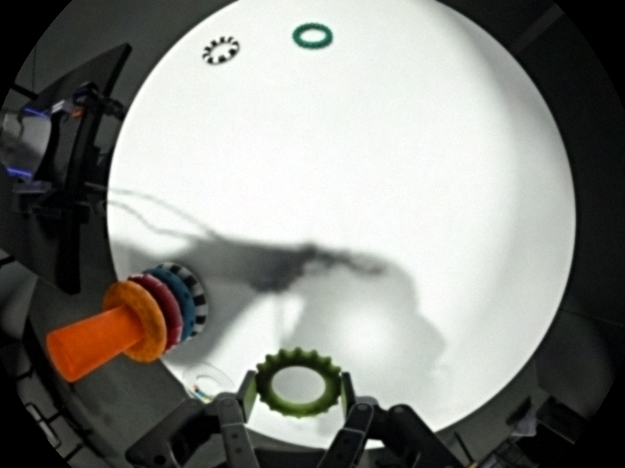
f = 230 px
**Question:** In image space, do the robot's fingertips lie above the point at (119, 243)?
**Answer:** No.

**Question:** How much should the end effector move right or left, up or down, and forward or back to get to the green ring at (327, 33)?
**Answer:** The gripper-frame move from the fingertips to the green ring at (327, 33) is 0.032 m to the right, 0.412 m up and 0.110 m forward.

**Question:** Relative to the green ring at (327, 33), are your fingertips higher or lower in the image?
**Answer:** The fingertips are lower in the image.

